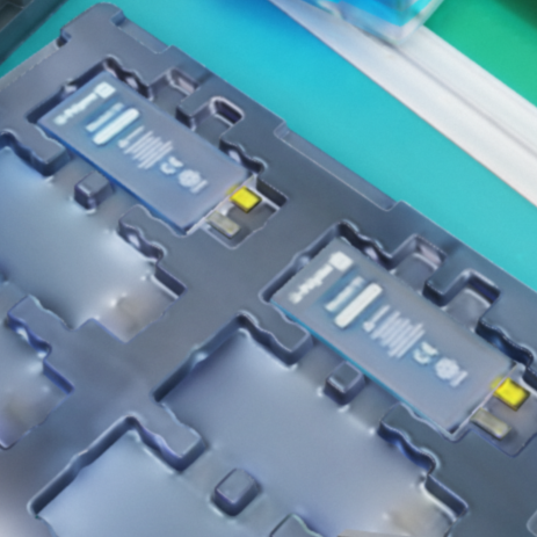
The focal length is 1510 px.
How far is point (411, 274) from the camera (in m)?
0.65
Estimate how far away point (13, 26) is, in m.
0.74
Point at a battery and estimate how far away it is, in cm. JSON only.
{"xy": [434, 360], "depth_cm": 61.1}
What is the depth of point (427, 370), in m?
0.61
